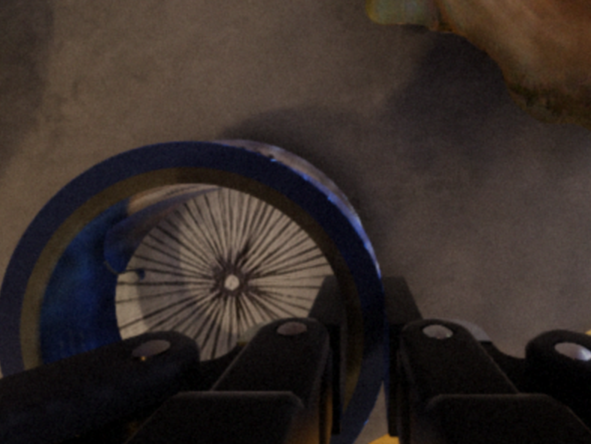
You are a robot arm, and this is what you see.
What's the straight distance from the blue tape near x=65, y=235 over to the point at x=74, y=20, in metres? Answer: 0.097 metres or so.
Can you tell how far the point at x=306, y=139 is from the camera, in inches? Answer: The camera is 4.9 inches from the point at x=306, y=139.
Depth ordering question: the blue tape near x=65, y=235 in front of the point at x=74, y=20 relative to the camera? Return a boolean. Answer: true
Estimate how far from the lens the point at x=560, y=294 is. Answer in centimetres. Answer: The point at x=560, y=294 sits about 10.9 centimetres away.
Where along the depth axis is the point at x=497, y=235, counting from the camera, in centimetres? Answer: Around 11.3 centimetres.
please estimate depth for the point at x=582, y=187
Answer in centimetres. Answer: Looks like 10.4 centimetres.
